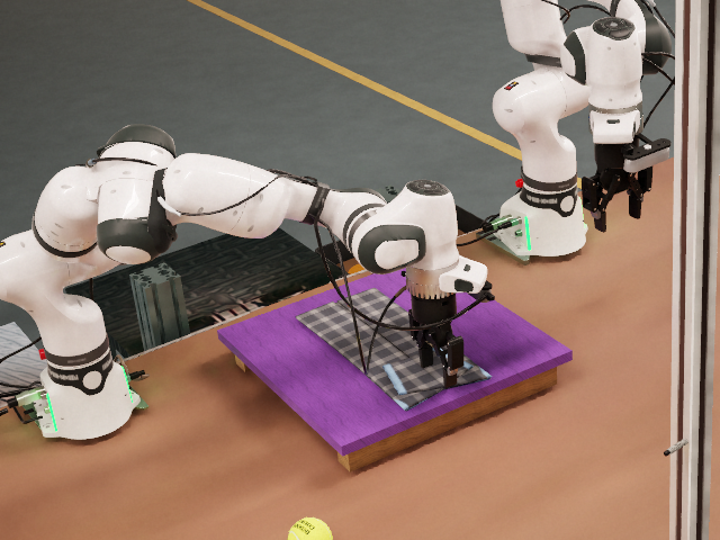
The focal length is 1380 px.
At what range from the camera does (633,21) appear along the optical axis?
7.625 ft

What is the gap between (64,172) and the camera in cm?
210.3

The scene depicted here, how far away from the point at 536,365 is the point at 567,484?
26.2 centimetres

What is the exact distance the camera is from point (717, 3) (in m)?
1.558

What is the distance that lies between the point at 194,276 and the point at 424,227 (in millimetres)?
1367

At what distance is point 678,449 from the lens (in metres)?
1.852

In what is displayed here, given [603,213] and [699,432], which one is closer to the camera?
[699,432]

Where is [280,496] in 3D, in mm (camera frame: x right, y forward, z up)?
(-131, 2273, -374)

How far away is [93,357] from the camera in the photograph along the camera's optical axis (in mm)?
2406

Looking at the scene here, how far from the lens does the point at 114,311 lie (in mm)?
3321

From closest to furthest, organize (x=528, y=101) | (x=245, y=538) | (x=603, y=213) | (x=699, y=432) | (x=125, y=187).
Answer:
(x=699, y=432) → (x=125, y=187) → (x=245, y=538) → (x=603, y=213) → (x=528, y=101)

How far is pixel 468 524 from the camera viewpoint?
216.2 centimetres

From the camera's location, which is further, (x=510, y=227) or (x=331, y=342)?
(x=510, y=227)

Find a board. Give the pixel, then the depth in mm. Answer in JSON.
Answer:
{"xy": [387, 426], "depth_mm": 2292}

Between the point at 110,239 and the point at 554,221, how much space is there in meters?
1.139

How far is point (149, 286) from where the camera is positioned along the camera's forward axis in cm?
277.1

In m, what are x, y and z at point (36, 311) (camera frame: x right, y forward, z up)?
(-0.549, 2.337, -0.070)

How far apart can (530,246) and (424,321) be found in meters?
0.687
